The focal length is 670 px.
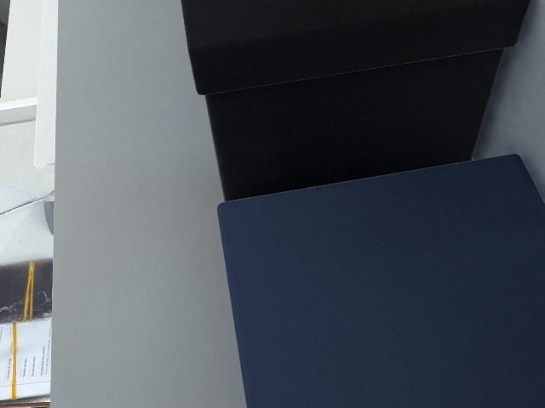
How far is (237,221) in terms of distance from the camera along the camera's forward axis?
0.884 feet

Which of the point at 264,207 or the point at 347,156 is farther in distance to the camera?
the point at 347,156

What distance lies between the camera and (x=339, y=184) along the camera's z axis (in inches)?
10.95

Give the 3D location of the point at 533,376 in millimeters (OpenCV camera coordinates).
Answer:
(88, 59, 225)

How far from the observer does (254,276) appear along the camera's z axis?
254 mm

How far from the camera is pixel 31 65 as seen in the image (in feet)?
3.122

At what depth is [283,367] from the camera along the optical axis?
0.231m

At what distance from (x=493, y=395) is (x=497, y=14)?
0.140 metres

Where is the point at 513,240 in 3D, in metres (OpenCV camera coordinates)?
(0.093, 0.014, 0.257)

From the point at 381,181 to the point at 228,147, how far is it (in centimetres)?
6.8

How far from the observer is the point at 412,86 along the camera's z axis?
0.281 m

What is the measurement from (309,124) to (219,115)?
0.040 meters

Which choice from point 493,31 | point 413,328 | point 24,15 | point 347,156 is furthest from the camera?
point 24,15

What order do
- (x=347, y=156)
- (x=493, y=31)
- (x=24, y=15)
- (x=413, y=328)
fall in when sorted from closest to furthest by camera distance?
(x=413, y=328) → (x=493, y=31) → (x=347, y=156) → (x=24, y=15)

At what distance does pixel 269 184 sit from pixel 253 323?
0.092 meters

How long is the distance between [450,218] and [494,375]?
2.57 inches

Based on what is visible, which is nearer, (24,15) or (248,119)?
(248,119)

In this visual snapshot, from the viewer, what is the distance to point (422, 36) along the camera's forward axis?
0.255 meters

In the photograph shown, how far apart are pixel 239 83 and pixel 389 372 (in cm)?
12.1

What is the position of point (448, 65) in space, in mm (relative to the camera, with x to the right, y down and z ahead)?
(72, -57, 275)

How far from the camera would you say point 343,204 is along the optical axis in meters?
0.272

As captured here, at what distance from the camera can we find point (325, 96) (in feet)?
0.908

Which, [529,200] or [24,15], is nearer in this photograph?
[529,200]
